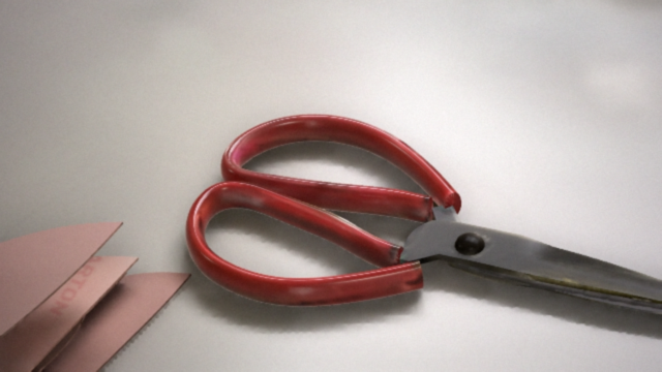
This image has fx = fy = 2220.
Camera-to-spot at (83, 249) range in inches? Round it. about 33 inches
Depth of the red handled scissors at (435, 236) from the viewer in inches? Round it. about 34 inches
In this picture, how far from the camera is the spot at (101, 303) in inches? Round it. about 34 inches
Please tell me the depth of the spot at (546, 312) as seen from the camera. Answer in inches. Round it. about 33 inches
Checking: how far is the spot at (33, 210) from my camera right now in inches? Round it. about 36 inches
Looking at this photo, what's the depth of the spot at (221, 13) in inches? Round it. about 39 inches
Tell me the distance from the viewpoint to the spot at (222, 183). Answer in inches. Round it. about 35 inches
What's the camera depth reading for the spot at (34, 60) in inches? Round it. about 38 inches
